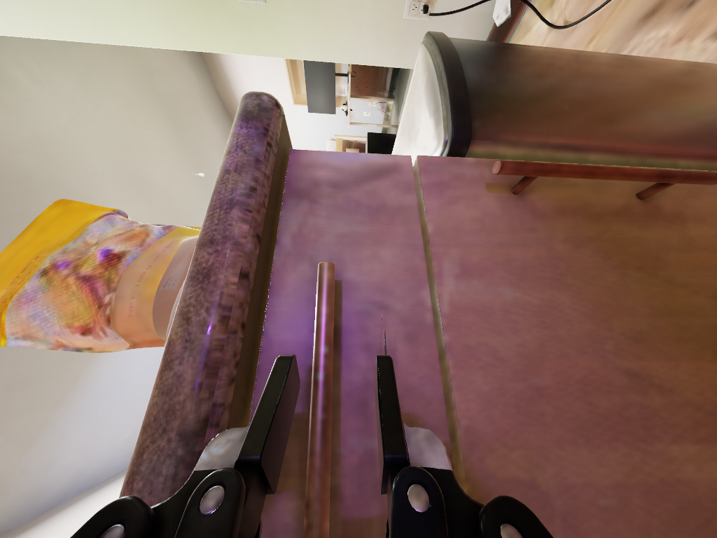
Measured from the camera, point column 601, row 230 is 18.7 cm away.
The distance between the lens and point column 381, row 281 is 15.9 cm.
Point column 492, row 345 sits 14.4 cm from the camera.
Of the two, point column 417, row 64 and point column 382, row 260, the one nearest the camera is point column 382, row 260.
